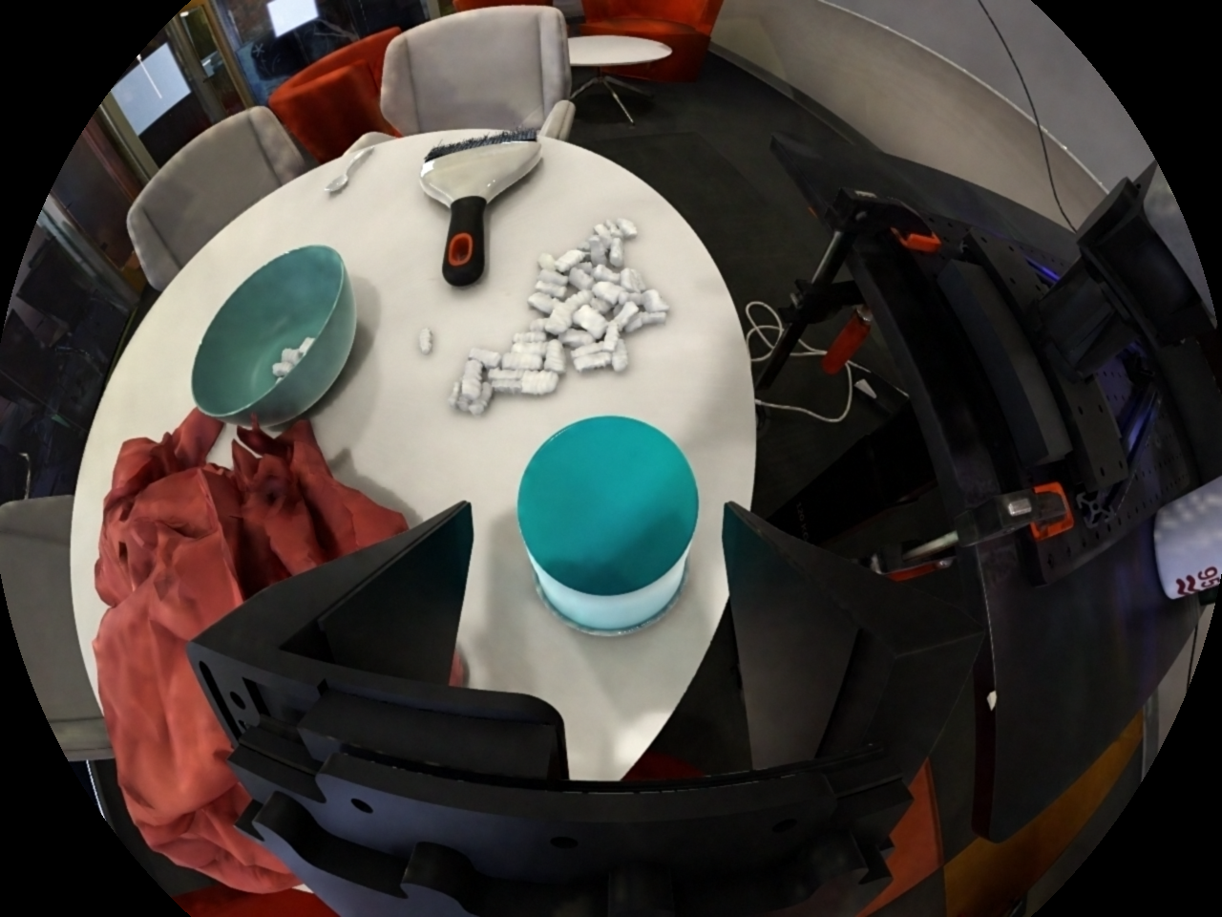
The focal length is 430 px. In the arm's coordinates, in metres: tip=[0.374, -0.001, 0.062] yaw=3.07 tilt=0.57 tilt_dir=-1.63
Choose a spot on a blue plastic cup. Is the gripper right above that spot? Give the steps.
Blue plastic cup: at (615, 470)
Going straight down, the gripper lands at: (598, 535)
Error right in the picture ~ 0.005 m
Error up in the picture ~ 0.022 m
Picture right, in the arm's axes = (cos(yaw), sin(yaw)) = (cos(3.07), sin(3.07)) = (-0.997, 0.072)
Picture up, in the arm's axes = (-sin(yaw), cos(yaw)) = (-0.072, -0.997)
Move = error right * picture right + error up * picture up = 0.005 * (-0.997, 0.072) + 0.022 * (-0.072, -0.997) = (-0.007, -0.022) m
New position = tip + move = (0.374, -0.001) + (-0.007, -0.022) = (0.367, -0.023) m
Distance to move = sqrt((-0.007)**2 + (-0.022)**2) = 0.023 m
Lined up (within 0.02 m)? 0.023 >= 0.02, so no
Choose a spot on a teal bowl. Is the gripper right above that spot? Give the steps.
Teal bowl: at (228, 366)
Going straight down, the gripper lands at: (598, 535)
Error right in the picture ~ -0.350 m
Error up in the picture ~ 0.152 m
Picture right, in the arm's axes = (cos(yaw), sin(yaw)) = (cos(3.07), sin(3.07)) = (-0.997, 0.072)
Picture up, in the arm's axes = (-sin(yaw), cos(yaw)) = (-0.072, -0.997)
Move = error right * picture right + error up * picture up = -0.350 * (-0.997, 0.072) + 0.152 * (-0.072, -0.997) = (0.338, -0.177) m
New position = tip + move = (0.374, -0.001) + (0.338, -0.177) = (0.712, -0.178) m
Distance to move = sqrt(0.338**2 + (-0.177)**2) = 0.382 m
Lined up (within 0.02 m)? 0.382 >= 0.02, so no
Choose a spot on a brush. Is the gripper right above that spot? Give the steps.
Brush: at (474, 179)
Going straight down, the gripper lands at: (598, 535)
Error right in the picture ~ -0.134 m
Error up in the picture ~ 0.359 m
Picture right, in the arm's axes = (cos(yaw), sin(yaw)) = (cos(3.07), sin(3.07)) = (-0.997, 0.072)
Picture up, in the arm's axes = (-sin(yaw), cos(yaw)) = (-0.072, -0.997)
Move = error right * picture right + error up * picture up = -0.134 * (-0.997, 0.072) + 0.359 * (-0.072, -0.997) = (0.108, -0.368) m
New position = tip + move = (0.374, -0.001) + (0.108, -0.368) = (0.482, -0.369) m
Distance to move = sqrt(0.108**2 + (-0.368)**2) = 0.384 m
Lined up (within 0.02 m)? 0.384 >= 0.02, so no
